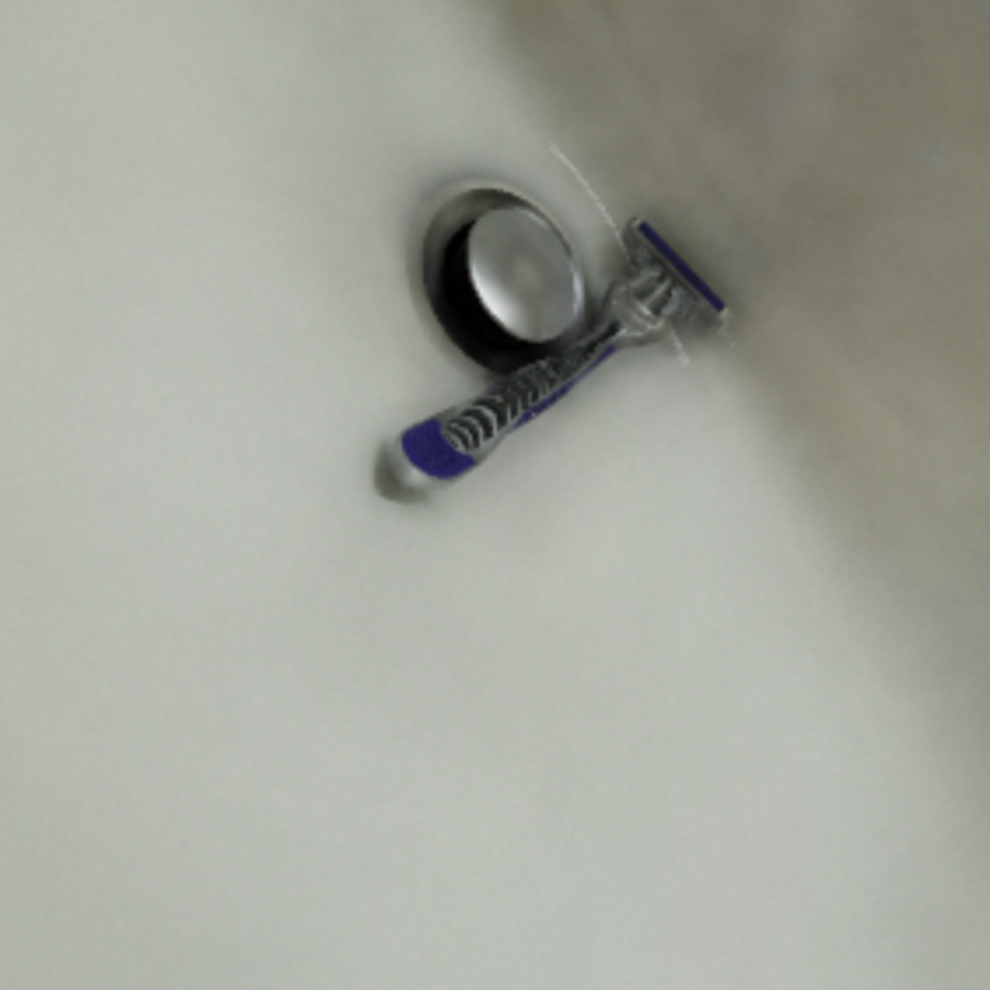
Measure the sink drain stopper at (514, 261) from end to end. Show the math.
Real span: about 3.6 cm
Edge pixels: (514, 209), (514, 341)
Apparent span = 341 - 209 = 132 px
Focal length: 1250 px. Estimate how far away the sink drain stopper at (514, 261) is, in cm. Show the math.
Distance from the camera = focal length * real span / apparent span = 1250 * 3.6 / 132 = 34.1 cm
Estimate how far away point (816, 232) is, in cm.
34.7
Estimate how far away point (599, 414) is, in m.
0.348
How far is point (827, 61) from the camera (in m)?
0.319
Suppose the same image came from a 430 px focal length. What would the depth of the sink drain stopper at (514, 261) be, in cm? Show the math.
Distance from the camera = focal length * real span / apparent span = 430 * 3.6 / 132 = 11.7 cm
